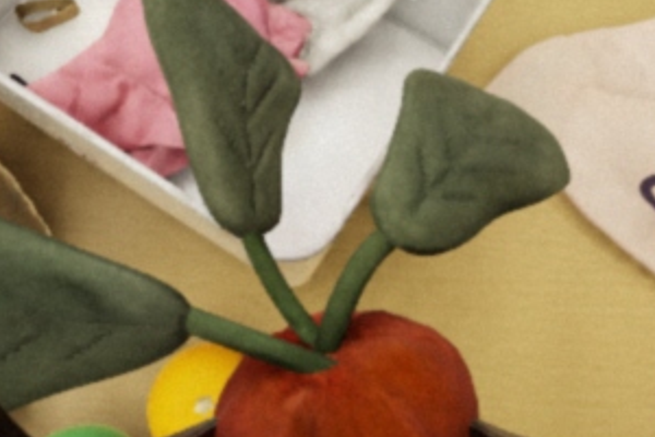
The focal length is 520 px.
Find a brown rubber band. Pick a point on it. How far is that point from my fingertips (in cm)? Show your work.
Where the fingertips would meet: at (337, 426), depth ≈ 15.2 cm
Brown rubber band: at (42, 3), depth ≈ 45.7 cm
Forward = object depth − fingertip depth = 45.7 − 15.2 = 30.5 cm
Right of the fingertips ≈ -25.9 cm
Down from the fingertips ≈ -23.5 cm
Total distance = √(forward² + right² + down²) = √(30.5² + (-25.9)² + (-23.5)²) = 46.4 cm
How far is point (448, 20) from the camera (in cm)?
45.1
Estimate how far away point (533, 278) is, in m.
0.418
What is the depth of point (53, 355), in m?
0.127
